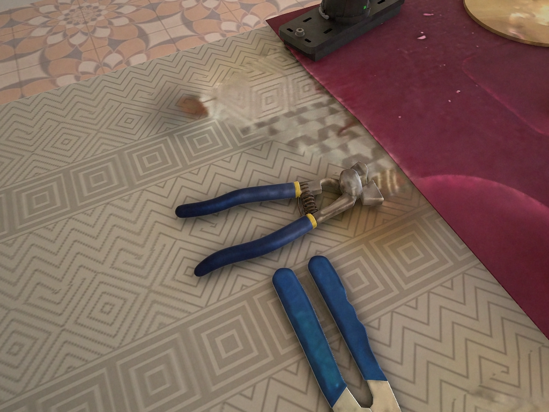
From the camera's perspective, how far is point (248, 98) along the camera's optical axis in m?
0.484

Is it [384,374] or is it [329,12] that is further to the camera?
[329,12]

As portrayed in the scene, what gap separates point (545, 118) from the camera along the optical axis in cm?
44.5

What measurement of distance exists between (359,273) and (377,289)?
0.020 meters

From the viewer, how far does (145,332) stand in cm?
31.7

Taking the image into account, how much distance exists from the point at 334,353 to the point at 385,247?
0.359 ft

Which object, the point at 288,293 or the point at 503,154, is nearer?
the point at 288,293

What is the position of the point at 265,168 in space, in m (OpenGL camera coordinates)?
(-0.010, 0.040, -0.416)

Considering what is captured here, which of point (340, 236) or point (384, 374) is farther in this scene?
point (340, 236)

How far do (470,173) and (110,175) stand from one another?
15.05 inches

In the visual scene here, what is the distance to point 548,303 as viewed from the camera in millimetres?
319

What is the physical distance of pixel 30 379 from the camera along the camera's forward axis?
299 mm

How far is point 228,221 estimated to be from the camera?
0.378 meters

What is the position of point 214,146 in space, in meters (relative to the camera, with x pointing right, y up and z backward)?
(-0.068, 0.067, -0.438)

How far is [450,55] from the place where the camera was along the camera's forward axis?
0.521 metres

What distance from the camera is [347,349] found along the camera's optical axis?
0.304 metres

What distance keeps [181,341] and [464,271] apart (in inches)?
9.82

